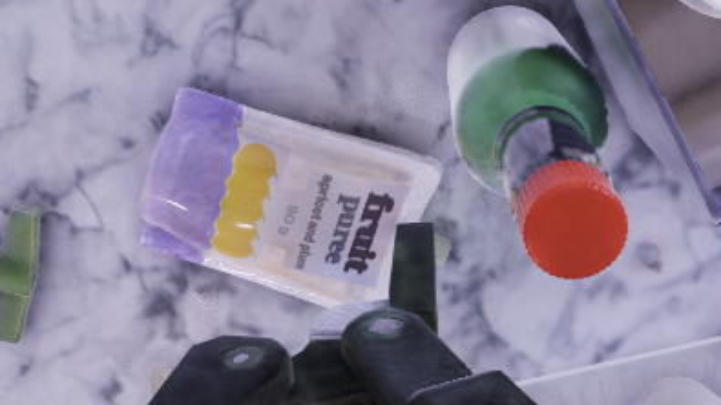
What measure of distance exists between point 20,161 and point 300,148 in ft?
0.40

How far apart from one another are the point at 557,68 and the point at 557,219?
0.08 metres

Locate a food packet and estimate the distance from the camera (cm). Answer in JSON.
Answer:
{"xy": [214, 176], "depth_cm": 35.0}

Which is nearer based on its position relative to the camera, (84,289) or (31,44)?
(31,44)

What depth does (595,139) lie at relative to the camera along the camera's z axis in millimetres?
252

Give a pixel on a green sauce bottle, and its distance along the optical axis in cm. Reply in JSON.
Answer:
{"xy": [504, 84], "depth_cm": 25.2}

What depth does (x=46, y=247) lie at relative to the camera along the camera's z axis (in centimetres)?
39.7

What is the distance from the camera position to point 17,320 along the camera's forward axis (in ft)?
1.31

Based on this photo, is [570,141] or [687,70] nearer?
[570,141]

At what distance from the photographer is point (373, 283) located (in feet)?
1.25

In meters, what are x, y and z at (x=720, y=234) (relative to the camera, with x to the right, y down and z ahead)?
(0.158, 0.014, 0.374)

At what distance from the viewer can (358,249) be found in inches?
14.59

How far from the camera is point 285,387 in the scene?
0.11 metres

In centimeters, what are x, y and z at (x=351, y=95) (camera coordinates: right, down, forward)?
(-0.3, -4.4, 36.4)

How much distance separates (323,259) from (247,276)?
3.7 cm

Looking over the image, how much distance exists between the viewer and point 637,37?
1.125 feet

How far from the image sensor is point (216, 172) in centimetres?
35.0

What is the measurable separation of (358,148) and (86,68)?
114 mm

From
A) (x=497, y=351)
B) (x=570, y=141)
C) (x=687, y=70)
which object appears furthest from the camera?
(x=497, y=351)
